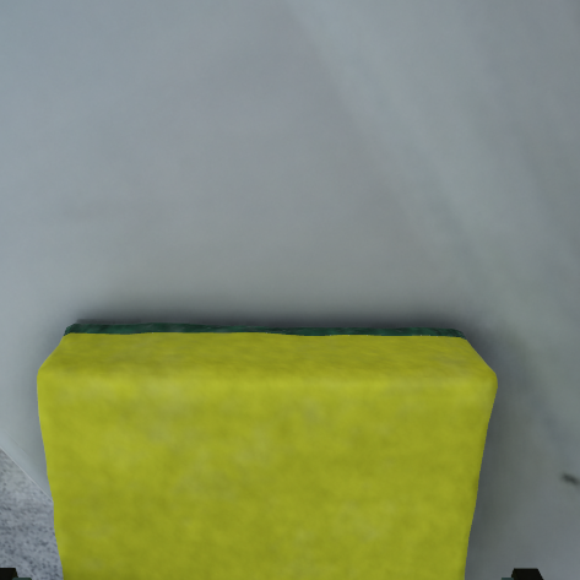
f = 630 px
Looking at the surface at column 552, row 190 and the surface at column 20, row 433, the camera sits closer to the surface at column 552, row 190.
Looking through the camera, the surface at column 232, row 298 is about 115 millimeters away.
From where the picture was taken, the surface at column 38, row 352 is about 116 millimeters away.
